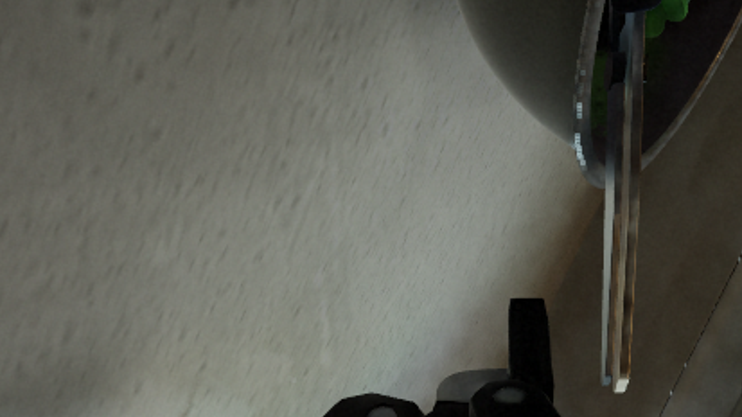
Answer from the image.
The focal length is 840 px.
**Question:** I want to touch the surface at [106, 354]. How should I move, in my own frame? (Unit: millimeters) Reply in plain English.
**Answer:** 132 millimeters to the left, 23 millimeters down and 40 millimeters forward in the gripper frame.

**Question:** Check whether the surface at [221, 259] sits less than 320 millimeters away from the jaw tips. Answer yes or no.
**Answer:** Yes

